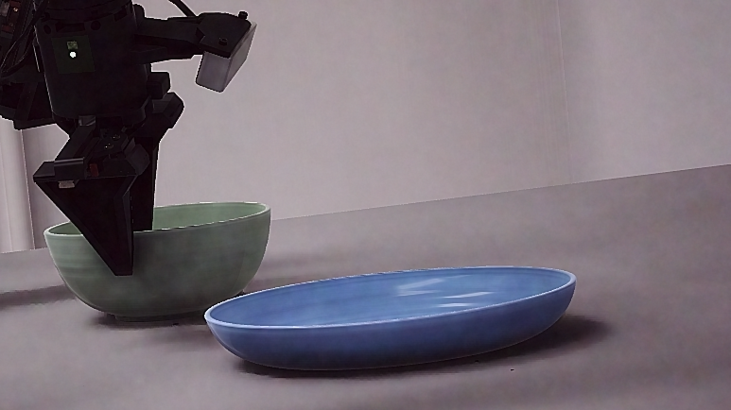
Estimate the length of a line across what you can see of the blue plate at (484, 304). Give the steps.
Actual size ≈ 18.5 cm
Edges: (214, 336), (570, 301)
Size in the image = sqrt((570 - 214)^2 + (336 - 301)^2) = 358 px
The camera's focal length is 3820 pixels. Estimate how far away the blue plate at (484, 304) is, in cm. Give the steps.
Depth = focal length * actual size / size in the image = 3820 * 18.5 / 358 = 197.4 cm
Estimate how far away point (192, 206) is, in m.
2.309
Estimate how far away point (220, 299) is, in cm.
222.7
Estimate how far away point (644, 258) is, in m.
2.285
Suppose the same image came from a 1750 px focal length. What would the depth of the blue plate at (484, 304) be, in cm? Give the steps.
Depth = focal length * actual size / size in the image = 1750 * 18.5 / 358 = 90.4 cm
